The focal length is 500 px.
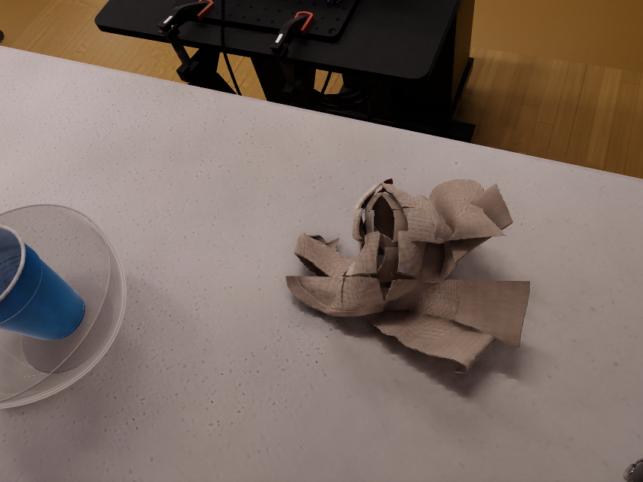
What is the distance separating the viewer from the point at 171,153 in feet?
2.099

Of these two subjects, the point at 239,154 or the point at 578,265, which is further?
the point at 239,154

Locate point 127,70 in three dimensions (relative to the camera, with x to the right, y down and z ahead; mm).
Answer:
(-791, -696, 2077)

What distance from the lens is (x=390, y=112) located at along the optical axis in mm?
1594

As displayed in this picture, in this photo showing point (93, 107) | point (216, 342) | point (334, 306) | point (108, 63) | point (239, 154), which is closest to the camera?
point (334, 306)

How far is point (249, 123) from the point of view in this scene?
641 millimetres

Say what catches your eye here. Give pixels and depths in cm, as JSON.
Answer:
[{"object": "crumpled beige wad", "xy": [430, 315], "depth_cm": 46.8}]

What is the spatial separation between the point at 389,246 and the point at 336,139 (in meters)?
0.195

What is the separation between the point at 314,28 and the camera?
760 mm

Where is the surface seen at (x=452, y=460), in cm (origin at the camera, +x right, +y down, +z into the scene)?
(11.1, 18.7, 41.8)

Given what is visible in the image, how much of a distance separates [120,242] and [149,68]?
1.692m

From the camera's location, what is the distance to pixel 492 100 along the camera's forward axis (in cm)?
167.8

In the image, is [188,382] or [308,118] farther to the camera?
[308,118]

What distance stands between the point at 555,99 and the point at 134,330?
1.582 metres

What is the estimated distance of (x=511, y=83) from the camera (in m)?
1.698

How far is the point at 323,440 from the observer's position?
0.446 m

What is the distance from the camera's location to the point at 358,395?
458 millimetres

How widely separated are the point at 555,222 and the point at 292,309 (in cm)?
28.5
